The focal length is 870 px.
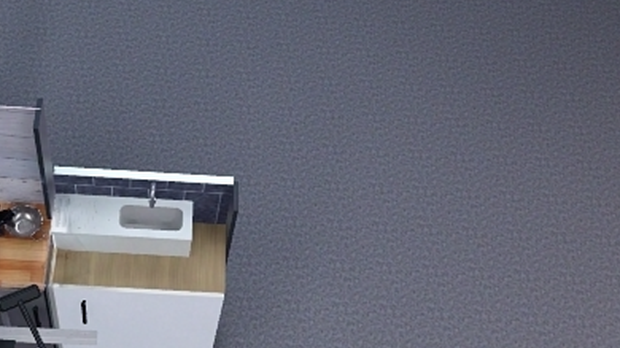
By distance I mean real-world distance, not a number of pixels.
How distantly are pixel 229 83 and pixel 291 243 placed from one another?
720 mm

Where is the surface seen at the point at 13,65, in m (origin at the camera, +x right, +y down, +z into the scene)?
(-1.123, -0.414, 3.219)

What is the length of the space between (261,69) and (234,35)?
19.5 centimetres

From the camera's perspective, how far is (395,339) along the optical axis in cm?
289.4

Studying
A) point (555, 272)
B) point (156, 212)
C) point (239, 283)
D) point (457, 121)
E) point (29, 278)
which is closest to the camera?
point (29, 278)

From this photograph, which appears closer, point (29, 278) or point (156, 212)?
point (29, 278)

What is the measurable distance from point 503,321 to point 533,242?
1.143ft

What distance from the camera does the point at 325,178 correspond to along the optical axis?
10.465 ft

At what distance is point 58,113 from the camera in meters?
3.137

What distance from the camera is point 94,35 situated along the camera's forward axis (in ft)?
11.046

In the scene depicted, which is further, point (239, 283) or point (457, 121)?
point (457, 121)

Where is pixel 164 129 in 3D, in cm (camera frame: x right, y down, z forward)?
(-53.4, -16.5, 318.3)

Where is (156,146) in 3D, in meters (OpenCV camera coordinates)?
(-0.555, -0.099, 3.135)

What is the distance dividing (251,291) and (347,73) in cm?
103.4

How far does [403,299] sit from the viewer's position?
297.9cm

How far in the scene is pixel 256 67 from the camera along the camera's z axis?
3.419 meters

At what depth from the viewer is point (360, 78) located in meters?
3.477

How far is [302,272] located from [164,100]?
2.792 ft

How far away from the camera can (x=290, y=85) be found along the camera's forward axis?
3400 millimetres

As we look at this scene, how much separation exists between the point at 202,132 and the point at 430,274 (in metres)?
0.952

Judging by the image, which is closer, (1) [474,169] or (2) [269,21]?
(1) [474,169]

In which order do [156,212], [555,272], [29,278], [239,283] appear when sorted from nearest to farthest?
[29,278]
[156,212]
[239,283]
[555,272]

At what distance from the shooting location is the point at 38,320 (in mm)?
2279
